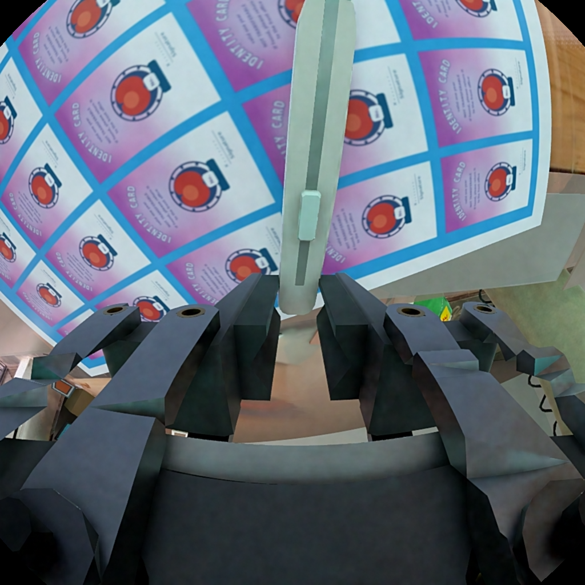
Comparing how far the spot at pixel (471,436) and the white cutter knife at pixel (335,28) are from the camera, the farther is the white cutter knife at pixel (335,28).
The spot at pixel (241,17) has a depth from the camera of six centimetres.
Of the spot at pixel (389,106) and the spot at pixel (326,178), the more remote from the camera is the spot at pixel (389,106).
The spot at pixel (435,51) is at a depth of seven centimetres.
Looking through the camera, the spot at pixel (525,127) is about nine centimetres away.
